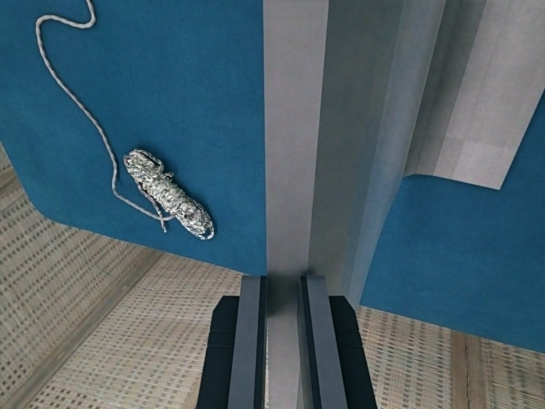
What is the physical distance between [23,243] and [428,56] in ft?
3.130

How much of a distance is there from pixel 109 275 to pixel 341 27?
4.122 feet

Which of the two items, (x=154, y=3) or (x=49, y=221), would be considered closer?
(x=154, y=3)

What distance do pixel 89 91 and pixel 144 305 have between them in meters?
0.743

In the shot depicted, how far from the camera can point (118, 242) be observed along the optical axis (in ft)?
3.931

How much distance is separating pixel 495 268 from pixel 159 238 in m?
0.546

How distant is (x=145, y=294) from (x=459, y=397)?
0.889m

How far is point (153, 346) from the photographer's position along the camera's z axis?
951 millimetres

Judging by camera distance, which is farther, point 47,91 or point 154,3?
point 47,91

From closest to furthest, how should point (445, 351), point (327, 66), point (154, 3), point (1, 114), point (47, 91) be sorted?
point (327, 66)
point (154, 3)
point (47, 91)
point (1, 114)
point (445, 351)

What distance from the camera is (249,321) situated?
88 mm

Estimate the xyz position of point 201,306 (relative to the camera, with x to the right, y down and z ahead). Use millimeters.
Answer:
(-198, 283, 1030)

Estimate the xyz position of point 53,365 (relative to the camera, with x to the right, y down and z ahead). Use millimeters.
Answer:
(-594, 436, 1008)

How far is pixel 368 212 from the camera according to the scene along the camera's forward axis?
14.9 centimetres

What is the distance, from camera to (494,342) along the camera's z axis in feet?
2.797

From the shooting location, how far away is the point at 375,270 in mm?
548

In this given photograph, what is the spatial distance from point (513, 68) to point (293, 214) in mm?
359

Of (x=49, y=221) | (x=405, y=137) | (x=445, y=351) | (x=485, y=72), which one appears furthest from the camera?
(x=49, y=221)

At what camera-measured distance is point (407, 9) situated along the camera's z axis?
0.101 metres

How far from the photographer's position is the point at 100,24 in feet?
1.606

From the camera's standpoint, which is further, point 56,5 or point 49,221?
point 49,221

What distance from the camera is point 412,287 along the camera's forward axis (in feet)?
1.773

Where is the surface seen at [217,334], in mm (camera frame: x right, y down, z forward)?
(-13, 32, 90)
